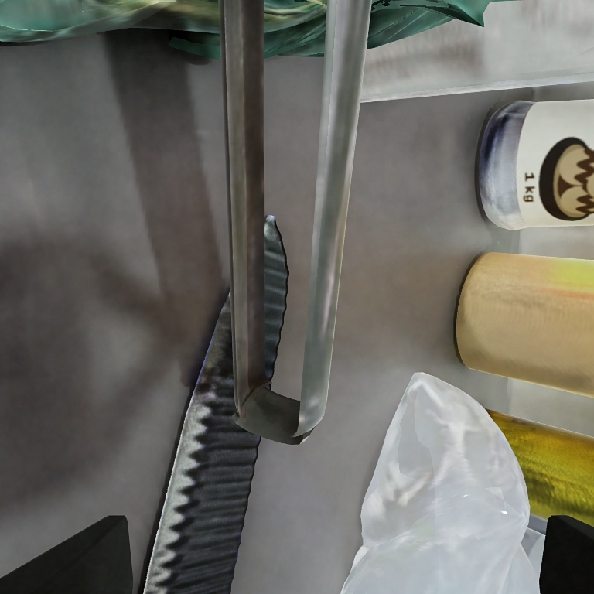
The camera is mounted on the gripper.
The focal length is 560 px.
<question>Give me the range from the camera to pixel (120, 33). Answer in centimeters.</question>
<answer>15.1 cm</answer>
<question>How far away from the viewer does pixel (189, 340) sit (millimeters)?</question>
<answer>185 mm</answer>
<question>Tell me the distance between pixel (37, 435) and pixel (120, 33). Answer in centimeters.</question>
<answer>11.1 cm</answer>
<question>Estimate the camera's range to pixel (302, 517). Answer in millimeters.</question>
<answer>250 mm</answer>
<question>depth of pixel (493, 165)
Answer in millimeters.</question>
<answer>328 mm</answer>
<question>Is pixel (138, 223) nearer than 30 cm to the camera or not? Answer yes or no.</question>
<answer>yes</answer>
